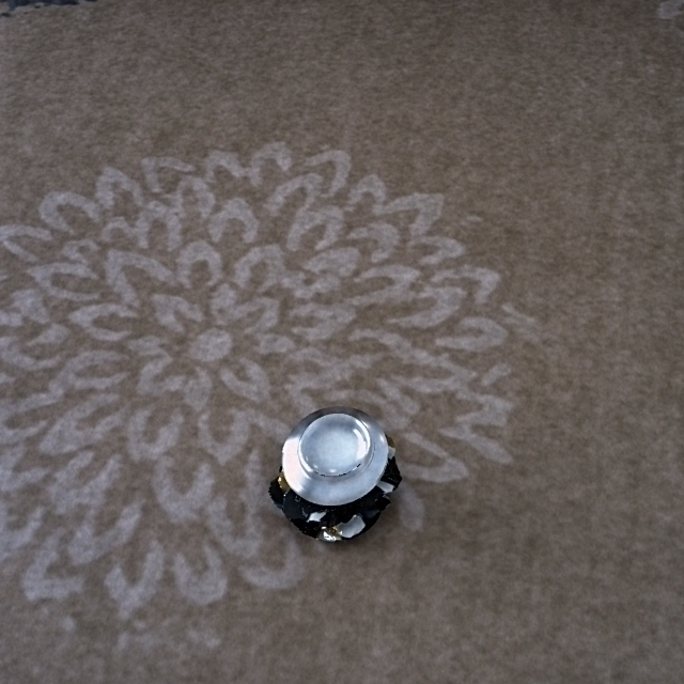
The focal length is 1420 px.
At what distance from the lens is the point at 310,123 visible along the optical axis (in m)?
1.125

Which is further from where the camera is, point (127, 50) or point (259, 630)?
point (127, 50)

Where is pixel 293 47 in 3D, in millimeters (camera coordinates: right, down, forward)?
(-41, -248, 1198)

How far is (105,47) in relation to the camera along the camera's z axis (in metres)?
1.202

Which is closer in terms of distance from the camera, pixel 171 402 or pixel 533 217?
pixel 171 402

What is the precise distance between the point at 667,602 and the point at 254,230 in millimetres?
407

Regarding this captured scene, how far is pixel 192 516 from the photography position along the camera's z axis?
33.78 inches

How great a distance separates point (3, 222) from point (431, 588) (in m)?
0.441

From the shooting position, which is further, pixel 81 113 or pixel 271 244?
pixel 81 113

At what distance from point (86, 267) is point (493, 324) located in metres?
0.291

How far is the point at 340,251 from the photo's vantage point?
1.020 meters

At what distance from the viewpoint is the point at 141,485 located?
2.871 feet

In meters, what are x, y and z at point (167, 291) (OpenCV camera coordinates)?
(-0.122, -0.035, 0.995)

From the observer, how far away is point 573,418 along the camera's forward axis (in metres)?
0.907

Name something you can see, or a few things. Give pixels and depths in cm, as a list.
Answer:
- small crumpled container [355,469]: 81.4 cm

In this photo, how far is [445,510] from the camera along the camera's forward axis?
33.79 inches

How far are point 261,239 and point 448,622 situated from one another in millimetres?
345

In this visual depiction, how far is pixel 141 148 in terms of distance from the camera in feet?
3.631
